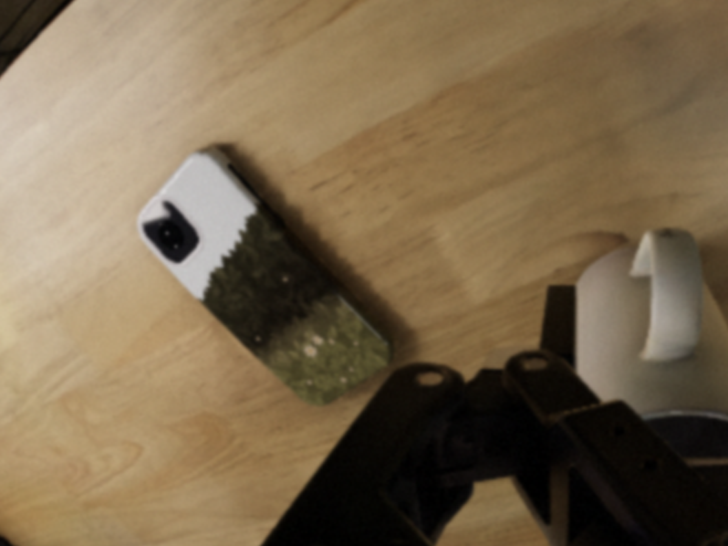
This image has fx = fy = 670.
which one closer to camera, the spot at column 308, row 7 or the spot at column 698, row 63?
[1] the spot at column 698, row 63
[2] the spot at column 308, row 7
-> [1] the spot at column 698, row 63
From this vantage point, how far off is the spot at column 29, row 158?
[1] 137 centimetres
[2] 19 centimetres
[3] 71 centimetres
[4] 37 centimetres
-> [4] 37 centimetres
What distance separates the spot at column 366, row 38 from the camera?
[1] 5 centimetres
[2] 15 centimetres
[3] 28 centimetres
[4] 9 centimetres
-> [3] 28 centimetres
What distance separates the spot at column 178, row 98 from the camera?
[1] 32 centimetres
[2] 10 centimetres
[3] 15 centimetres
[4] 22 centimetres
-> [1] 32 centimetres
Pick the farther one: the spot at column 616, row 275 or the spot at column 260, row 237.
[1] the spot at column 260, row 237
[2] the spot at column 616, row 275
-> [1] the spot at column 260, row 237
